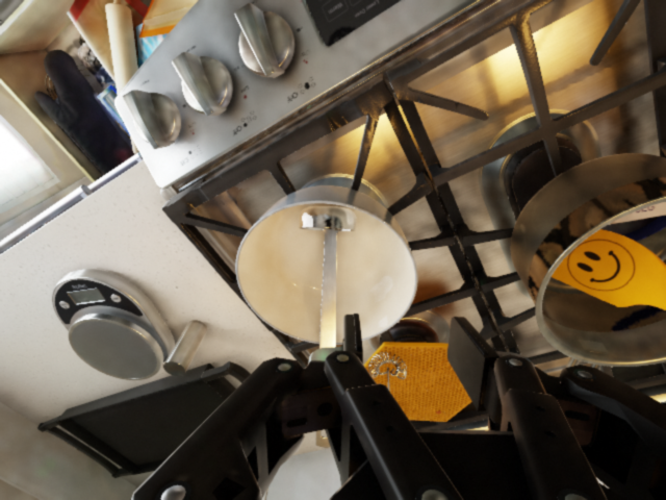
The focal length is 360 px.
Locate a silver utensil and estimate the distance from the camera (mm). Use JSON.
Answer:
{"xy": [311, 219], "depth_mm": 331}

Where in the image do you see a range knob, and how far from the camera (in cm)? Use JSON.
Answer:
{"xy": [151, 108], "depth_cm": 35.4}

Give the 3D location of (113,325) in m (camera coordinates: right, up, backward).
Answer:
(-0.322, -0.111, -0.526)

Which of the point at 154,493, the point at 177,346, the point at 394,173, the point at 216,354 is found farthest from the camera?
the point at 216,354

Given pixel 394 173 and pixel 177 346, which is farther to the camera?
pixel 177 346

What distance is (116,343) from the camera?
54.8 cm

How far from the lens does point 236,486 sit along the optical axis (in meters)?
0.071

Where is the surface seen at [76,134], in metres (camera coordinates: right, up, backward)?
(-0.745, 0.334, -1.041)

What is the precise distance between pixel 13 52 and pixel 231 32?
1.118 metres

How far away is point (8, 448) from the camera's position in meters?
0.745

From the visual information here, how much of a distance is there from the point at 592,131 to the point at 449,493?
446mm

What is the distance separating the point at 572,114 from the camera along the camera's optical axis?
30.9cm

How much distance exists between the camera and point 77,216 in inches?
18.66

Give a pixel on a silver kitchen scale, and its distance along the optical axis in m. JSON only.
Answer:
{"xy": [87, 308], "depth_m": 0.538}

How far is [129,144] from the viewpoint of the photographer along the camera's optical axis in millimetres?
1101

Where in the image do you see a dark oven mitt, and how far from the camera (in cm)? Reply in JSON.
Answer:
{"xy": [80, 106], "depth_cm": 100.4}

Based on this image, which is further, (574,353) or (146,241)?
(146,241)

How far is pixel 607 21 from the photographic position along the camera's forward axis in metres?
0.332

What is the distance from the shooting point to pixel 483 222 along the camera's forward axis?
0.457m

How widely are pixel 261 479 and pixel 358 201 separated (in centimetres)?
24.7

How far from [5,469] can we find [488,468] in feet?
3.398
